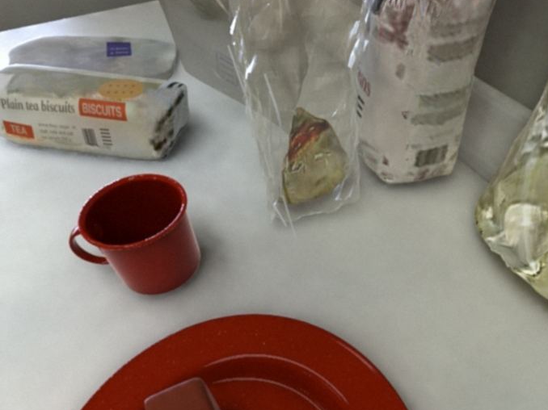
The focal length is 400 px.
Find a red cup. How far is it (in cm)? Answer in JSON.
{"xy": [152, 210], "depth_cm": 39.9}
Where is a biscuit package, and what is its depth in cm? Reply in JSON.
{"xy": [82, 119], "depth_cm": 49.0}
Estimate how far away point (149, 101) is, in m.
0.481
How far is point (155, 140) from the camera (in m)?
0.494
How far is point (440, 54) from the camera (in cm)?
34.9
